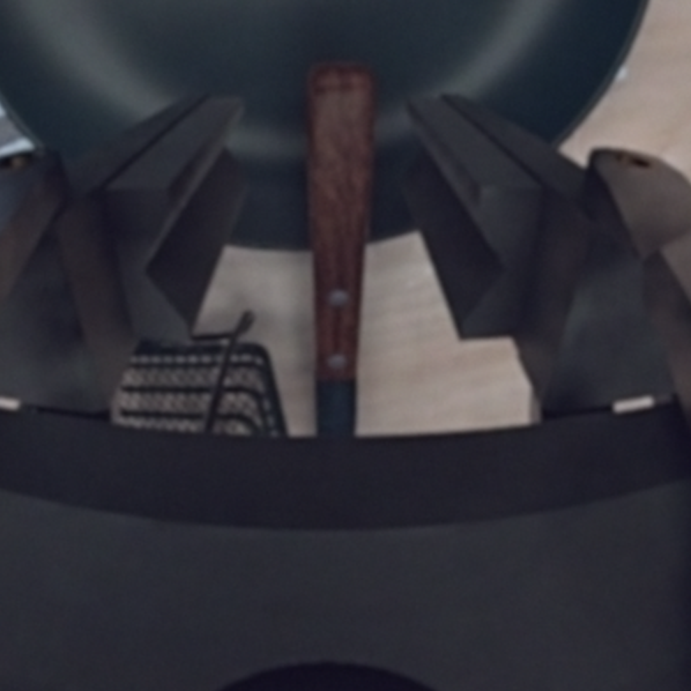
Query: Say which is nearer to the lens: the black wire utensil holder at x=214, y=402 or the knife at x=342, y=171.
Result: The knife.
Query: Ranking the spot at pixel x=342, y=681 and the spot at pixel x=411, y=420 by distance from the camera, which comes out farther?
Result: The spot at pixel x=411, y=420.
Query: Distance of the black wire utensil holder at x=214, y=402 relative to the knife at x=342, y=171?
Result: 6.8 centimeters.
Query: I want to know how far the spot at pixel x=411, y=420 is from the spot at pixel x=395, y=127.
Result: 12.8 centimeters.
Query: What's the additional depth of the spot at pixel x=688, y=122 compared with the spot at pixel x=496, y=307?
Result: 8.3 centimeters.
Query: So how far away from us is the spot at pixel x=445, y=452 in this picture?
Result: 2.2 centimeters.
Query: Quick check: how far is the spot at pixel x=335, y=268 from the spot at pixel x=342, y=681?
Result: 11.7 centimeters.
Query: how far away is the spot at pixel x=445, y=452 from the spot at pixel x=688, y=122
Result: 19.2 centimeters.
